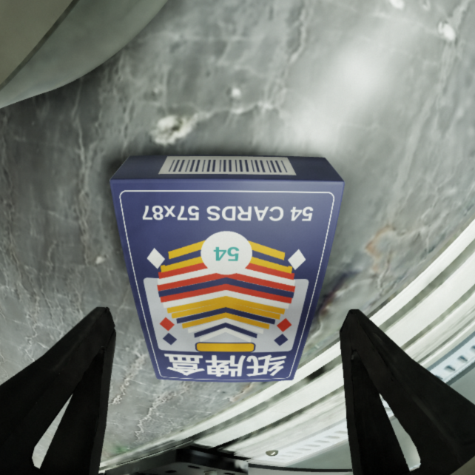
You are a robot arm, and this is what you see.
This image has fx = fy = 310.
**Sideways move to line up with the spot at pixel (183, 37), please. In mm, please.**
left 13 millimeters

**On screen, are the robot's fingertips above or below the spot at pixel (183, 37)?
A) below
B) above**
A) below

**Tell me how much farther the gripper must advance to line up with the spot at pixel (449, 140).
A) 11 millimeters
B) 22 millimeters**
B) 22 millimeters

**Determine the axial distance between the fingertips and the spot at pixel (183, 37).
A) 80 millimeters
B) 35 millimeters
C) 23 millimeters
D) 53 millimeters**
C) 23 millimeters

